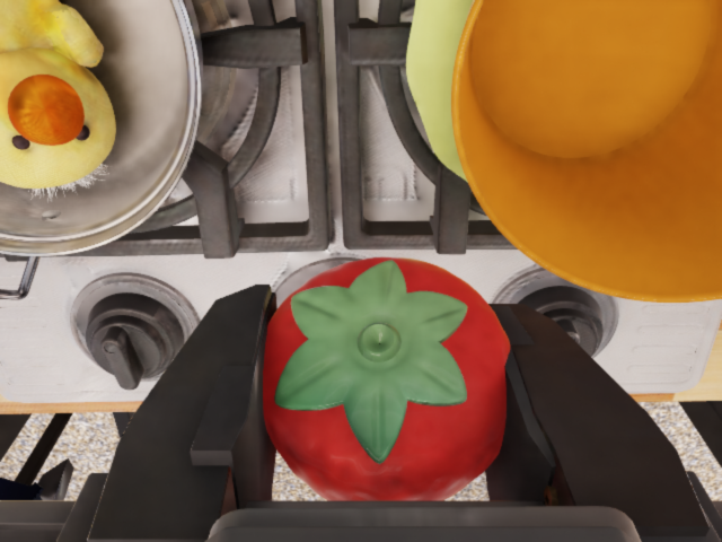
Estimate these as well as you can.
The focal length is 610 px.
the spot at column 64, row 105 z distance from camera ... 14.0 centimetres
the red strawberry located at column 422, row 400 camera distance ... 8.1 centimetres
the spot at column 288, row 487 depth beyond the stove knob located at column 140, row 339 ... 84.4 centimetres
